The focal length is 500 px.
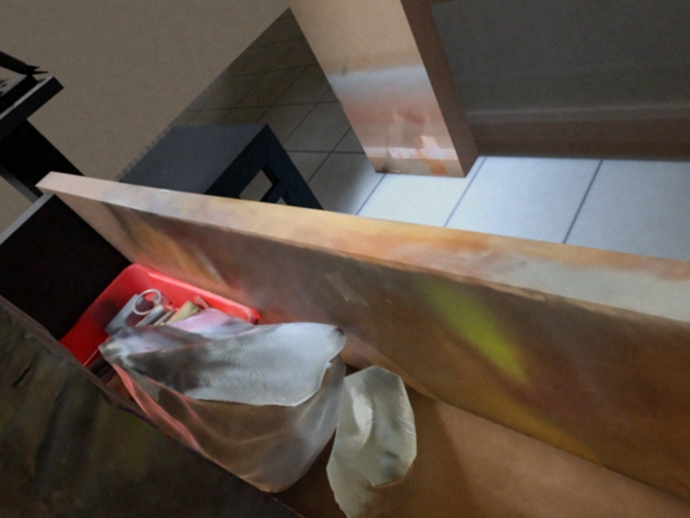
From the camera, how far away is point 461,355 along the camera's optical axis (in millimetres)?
203

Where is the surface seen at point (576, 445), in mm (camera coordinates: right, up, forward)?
(99, -80, 212)

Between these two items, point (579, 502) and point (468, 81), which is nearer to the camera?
point (579, 502)

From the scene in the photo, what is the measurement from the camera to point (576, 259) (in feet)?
0.460

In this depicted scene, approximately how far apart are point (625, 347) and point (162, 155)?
1.215 m

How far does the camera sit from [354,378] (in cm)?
26.2

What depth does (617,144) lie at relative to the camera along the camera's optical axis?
1.086 meters

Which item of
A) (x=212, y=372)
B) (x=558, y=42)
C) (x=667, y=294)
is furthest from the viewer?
(x=558, y=42)

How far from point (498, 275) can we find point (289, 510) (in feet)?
0.306

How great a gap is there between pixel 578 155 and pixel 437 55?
40.5cm

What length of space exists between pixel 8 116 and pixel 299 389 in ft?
1.240

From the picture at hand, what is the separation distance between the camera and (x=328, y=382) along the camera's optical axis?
0.244 metres

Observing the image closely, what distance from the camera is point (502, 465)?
23.3 cm

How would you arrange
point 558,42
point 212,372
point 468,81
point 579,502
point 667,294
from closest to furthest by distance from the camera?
point 667,294 < point 212,372 < point 579,502 < point 558,42 < point 468,81

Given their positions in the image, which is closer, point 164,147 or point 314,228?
point 314,228

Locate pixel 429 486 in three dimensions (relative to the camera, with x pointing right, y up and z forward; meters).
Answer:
(0.041, -0.111, 0.242)

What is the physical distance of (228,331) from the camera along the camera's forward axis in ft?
0.926

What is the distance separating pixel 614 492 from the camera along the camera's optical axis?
0.677ft

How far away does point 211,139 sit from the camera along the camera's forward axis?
3.719 feet

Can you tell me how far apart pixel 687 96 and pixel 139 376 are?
108.8cm

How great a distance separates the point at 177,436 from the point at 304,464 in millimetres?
72

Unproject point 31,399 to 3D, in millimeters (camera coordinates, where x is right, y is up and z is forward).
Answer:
(-88, -39, 140)

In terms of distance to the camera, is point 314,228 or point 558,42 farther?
point 558,42
